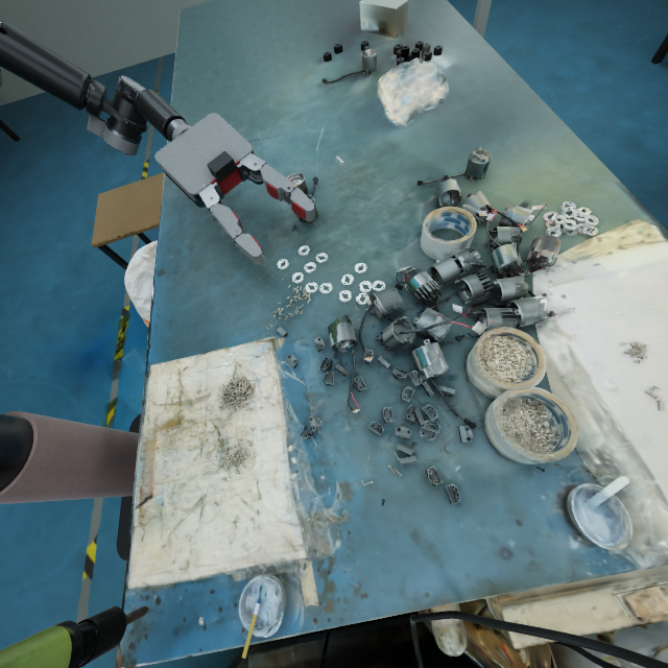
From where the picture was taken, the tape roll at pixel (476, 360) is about 443 millimetres away.
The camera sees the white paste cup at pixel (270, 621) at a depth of 385 millimetres.
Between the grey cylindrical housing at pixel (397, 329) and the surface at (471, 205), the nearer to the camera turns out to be the grey cylindrical housing at pixel (397, 329).
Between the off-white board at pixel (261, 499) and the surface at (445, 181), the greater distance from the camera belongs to the surface at (445, 181).
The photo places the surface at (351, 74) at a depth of 916 millimetres.
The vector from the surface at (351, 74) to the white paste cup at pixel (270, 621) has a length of 1266 millimetres.
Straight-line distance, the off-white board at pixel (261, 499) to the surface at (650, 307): 667 millimetres.
